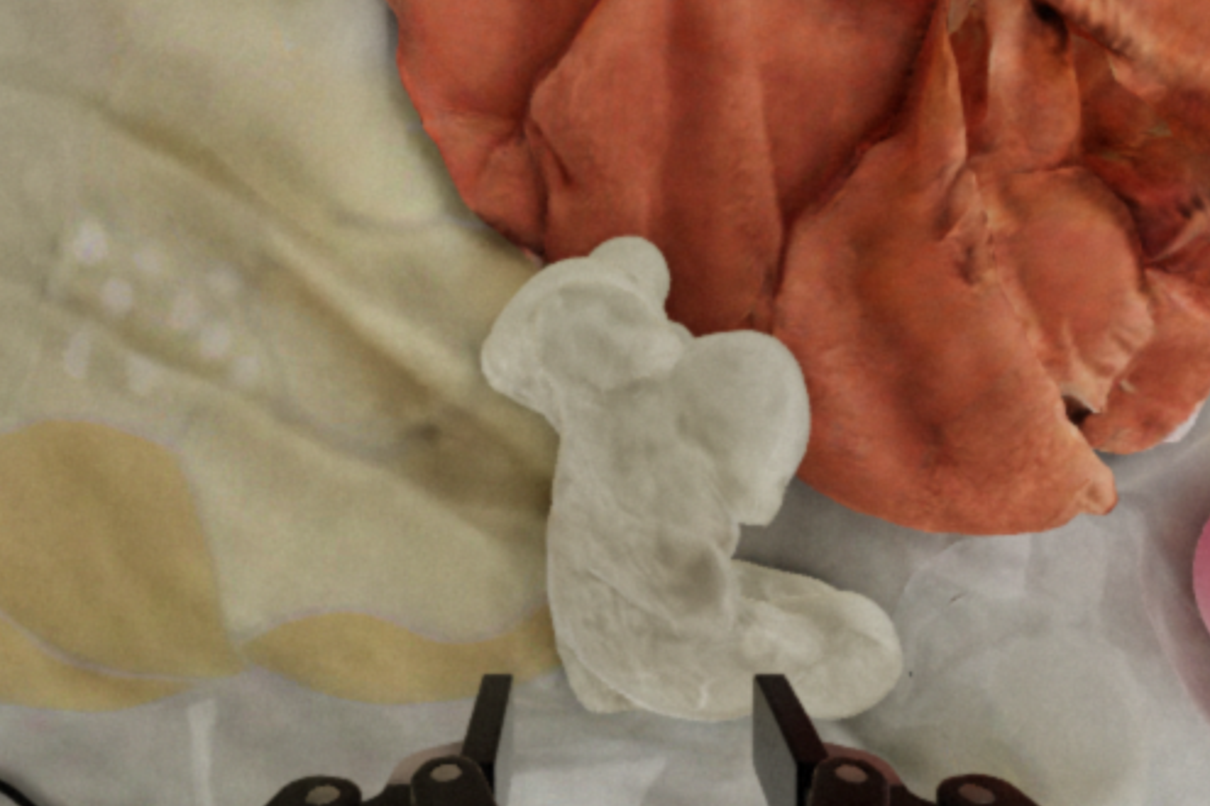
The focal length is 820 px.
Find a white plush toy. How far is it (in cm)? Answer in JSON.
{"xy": [690, 619], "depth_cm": 25.7}
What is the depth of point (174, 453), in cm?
32.6
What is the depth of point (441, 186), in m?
0.337
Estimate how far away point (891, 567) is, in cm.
33.4
